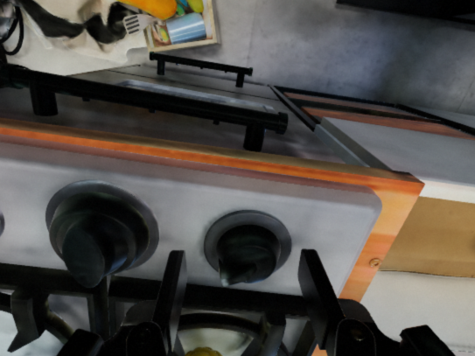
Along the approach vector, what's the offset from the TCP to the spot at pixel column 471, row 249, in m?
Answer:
0.111m.
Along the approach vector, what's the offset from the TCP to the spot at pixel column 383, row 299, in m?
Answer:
0.074m.
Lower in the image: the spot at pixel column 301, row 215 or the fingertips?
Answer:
The fingertips.
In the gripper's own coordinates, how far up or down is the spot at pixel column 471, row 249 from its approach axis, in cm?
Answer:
10.5cm down.
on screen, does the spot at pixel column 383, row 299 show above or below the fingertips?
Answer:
Below.
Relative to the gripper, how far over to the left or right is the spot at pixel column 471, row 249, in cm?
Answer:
26.9cm right.
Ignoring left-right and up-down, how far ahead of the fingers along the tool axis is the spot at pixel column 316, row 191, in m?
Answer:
0.009m.
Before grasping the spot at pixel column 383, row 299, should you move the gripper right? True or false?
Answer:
True.
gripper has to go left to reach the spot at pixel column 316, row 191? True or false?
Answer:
False.
